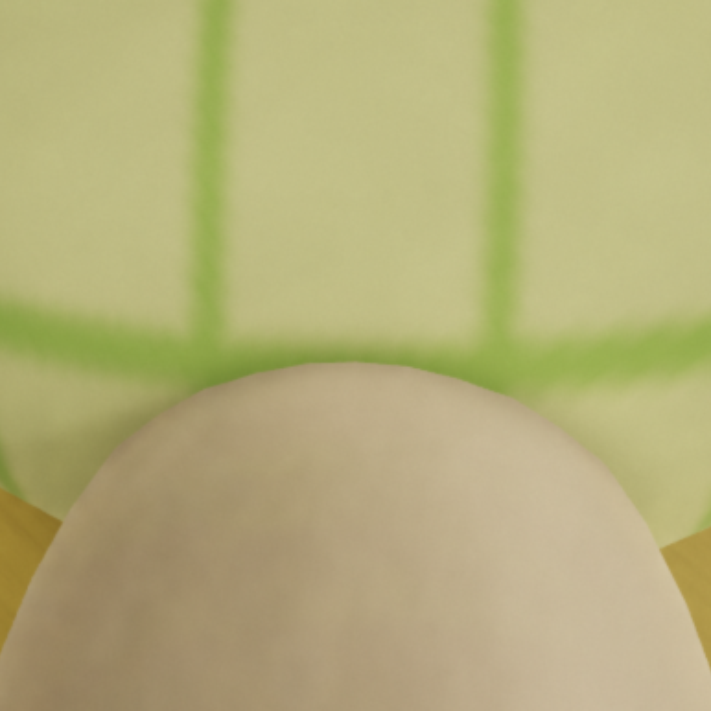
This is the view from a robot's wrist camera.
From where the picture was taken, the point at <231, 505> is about 2.7 in away.
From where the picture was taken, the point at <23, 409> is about 3.4 in away.
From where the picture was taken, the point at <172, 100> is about 3.1 in away.
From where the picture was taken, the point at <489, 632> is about 2.4 in away.
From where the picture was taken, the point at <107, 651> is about 2.5 in away.
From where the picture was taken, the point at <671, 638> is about 2.8 in away.
